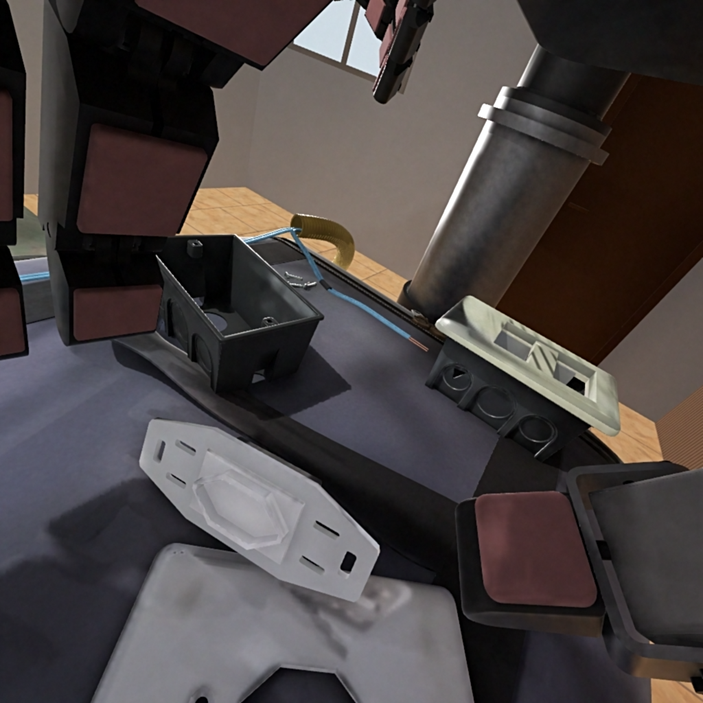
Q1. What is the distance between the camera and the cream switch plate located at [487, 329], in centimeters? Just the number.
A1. 23.8

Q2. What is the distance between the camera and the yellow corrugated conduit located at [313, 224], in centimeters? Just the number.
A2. 38.4

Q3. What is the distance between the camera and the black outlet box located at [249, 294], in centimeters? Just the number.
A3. 24.0

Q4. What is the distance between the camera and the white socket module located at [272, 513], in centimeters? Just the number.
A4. 12.1

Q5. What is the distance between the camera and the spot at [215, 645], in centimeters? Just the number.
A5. 11.2

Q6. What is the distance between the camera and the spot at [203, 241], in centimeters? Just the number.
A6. 22.9

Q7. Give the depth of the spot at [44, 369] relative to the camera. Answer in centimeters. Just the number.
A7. 17.3

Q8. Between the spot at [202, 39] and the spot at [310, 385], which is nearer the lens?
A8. spot at [202, 39]

